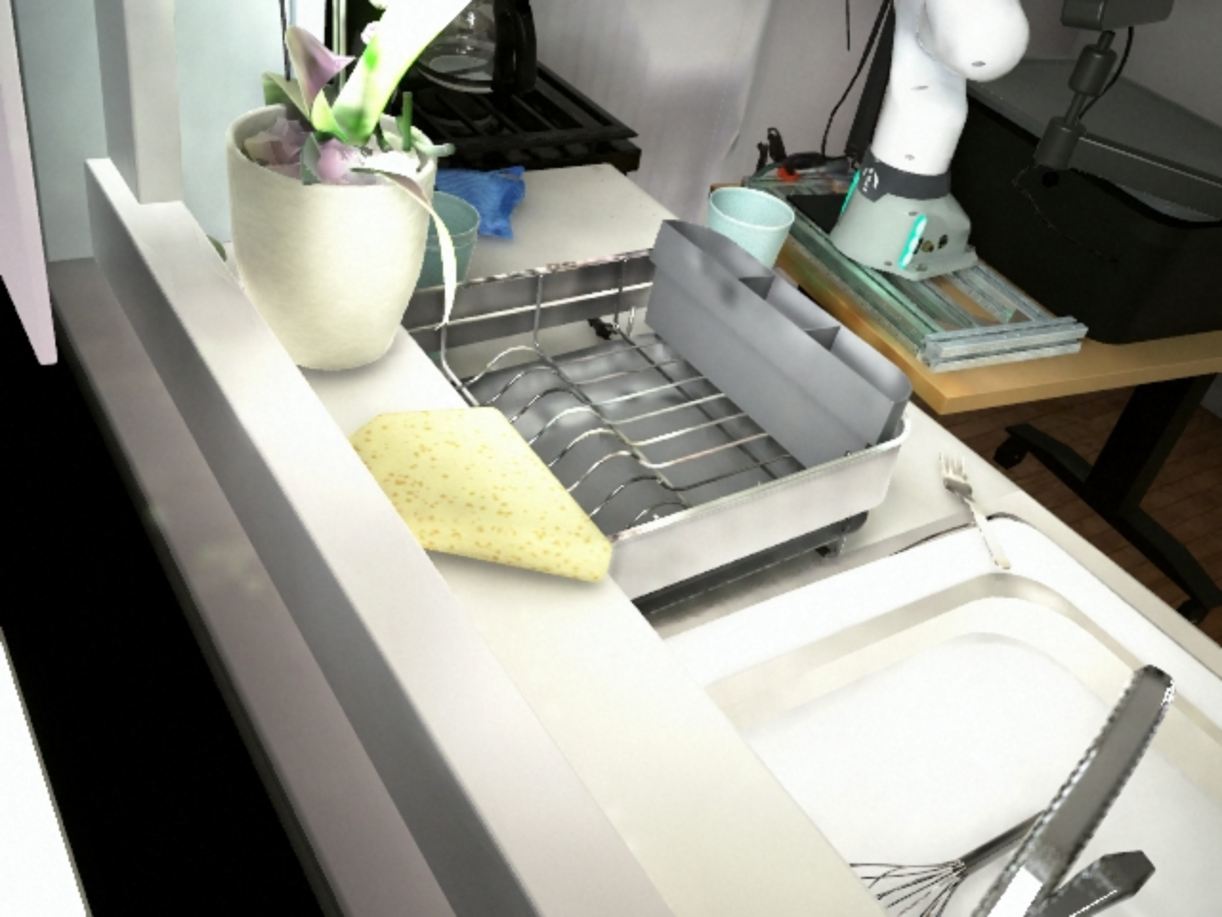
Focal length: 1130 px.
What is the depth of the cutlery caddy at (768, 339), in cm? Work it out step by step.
Physical size ≈ 10.8 cm
Opposite edges: (727, 395), (803, 295)
Apparent size = √((803 - 727)² + (395 - 295)²) = 126 px
Distance = focal length · physical size / apparent size = 1130 · 10.8 / 126 = 96.9 cm
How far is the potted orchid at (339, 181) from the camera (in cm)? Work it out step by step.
Physical size ≈ 9.1 cm
Opposite edges: (227, 176), (433, 187)
Apparent size = √((433 - 227)² + (187 - 176)²) = 206 px
Distance = focal length · physical size / apparent size = 1130 · 9.1 / 206 = 49.9 cm
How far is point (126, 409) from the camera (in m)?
0.517
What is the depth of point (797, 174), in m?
1.823
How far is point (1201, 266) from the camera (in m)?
1.579
